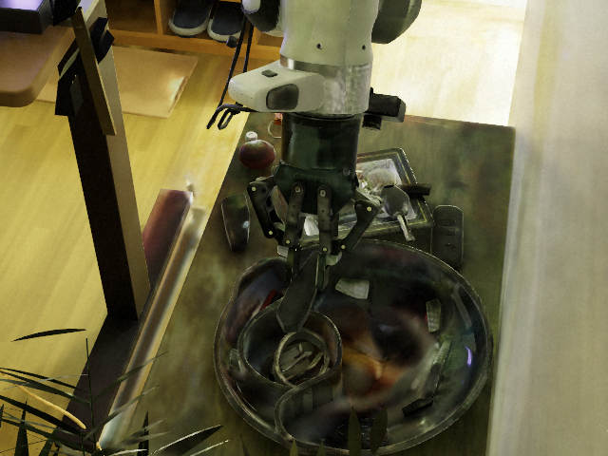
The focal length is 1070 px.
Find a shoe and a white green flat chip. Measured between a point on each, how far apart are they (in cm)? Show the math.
Shoe: pixel (182, 24), depth ≈ 273.7 cm
White green flat chip: pixel (355, 291), depth ≈ 115.1 cm
Difference across the image ≈ 69.6 cm
Depth difference = 273.7 − 115.1 = 158.6 cm
Distance = √(difference across the image² + depth difference²) = √(69.6² + 158.6²) = 173.2 cm
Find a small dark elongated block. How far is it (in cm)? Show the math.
Position in the image: (418, 406)
Edge pixels: (402, 412), (433, 398)
Apparent size = √((433 − 402)² + (412 − 398)²) = 34 px
Actual size ≈ 3.3 cm
Distance from the camera = focal length × actual size / apparent size = 1070 × 3.3 / 34 = 103.9 cm
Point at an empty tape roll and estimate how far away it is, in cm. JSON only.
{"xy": [323, 344], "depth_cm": 107.8}
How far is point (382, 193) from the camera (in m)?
1.233
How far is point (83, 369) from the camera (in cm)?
205.2
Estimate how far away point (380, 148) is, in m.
1.345
